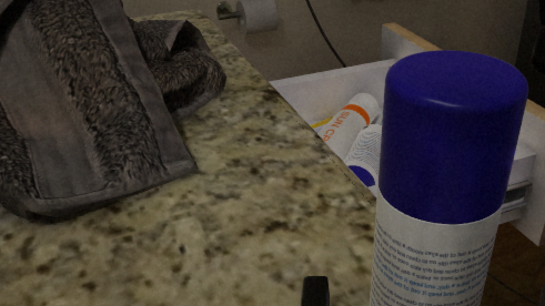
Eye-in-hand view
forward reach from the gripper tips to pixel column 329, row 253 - 102 mm
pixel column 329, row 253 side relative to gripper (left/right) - Left
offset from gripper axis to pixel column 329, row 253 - 30 mm left, 25 mm down
